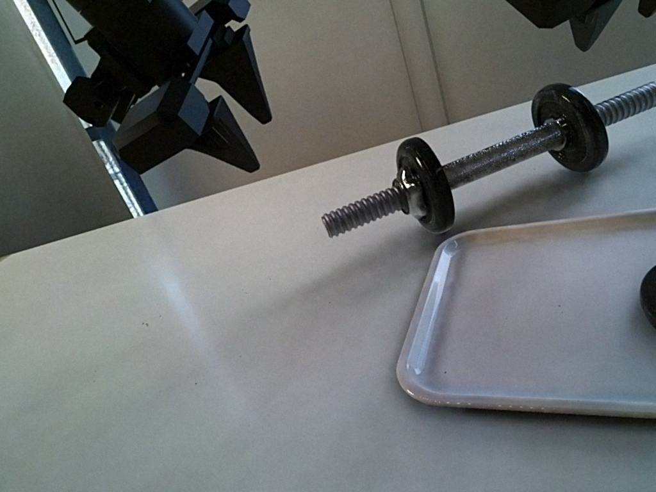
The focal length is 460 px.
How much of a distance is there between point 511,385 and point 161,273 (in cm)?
47.5

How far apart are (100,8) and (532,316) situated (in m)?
0.34

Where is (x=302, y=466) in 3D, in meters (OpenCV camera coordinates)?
(-0.014, 0.123, 0.258)

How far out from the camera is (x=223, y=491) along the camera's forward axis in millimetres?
261

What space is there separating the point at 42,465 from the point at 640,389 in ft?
1.26

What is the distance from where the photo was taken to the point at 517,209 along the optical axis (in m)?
0.44

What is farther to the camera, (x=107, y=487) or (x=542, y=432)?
(x=107, y=487)

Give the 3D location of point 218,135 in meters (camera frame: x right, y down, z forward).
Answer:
(-0.081, -0.082, 0.342)

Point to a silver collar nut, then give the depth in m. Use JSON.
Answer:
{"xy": [414, 208], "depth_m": 0.426}

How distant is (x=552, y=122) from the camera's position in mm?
442

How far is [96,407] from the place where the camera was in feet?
1.24

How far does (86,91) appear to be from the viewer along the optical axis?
1.067 feet

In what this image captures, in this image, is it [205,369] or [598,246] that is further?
[205,369]

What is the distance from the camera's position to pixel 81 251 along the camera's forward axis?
2.764 feet

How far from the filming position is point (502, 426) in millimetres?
239

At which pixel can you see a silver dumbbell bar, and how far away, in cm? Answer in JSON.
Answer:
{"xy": [466, 173], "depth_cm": 43.0}

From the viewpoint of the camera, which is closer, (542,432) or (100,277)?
(542,432)

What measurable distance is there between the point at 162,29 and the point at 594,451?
0.34 meters

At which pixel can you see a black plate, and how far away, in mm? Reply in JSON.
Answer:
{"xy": [434, 193], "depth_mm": 396}

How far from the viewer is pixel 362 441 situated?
0.853 ft
